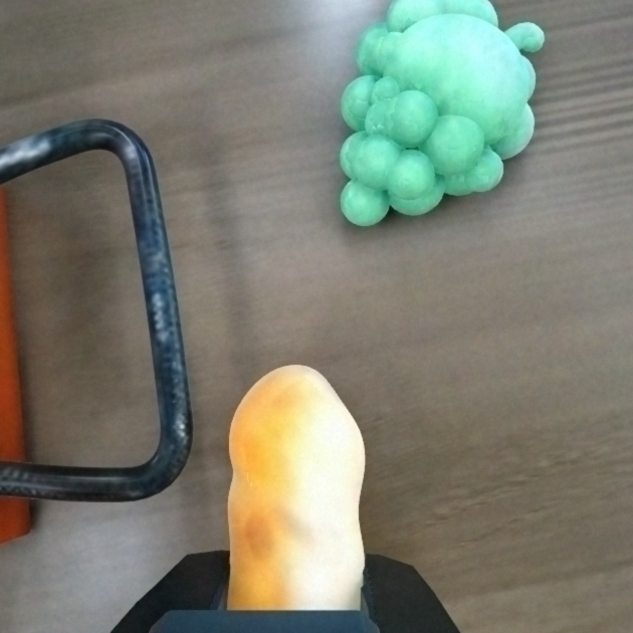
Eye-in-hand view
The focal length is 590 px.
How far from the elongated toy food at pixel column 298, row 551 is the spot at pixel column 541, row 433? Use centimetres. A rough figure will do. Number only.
9
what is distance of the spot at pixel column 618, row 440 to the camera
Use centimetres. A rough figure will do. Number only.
18
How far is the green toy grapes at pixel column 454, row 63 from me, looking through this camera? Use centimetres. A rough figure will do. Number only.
16
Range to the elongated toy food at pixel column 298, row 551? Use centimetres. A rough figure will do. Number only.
12
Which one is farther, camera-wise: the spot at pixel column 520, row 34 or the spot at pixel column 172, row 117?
spot at pixel column 172, row 117
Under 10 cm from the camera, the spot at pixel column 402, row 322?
No
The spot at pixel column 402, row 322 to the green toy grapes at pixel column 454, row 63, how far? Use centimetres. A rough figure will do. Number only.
8
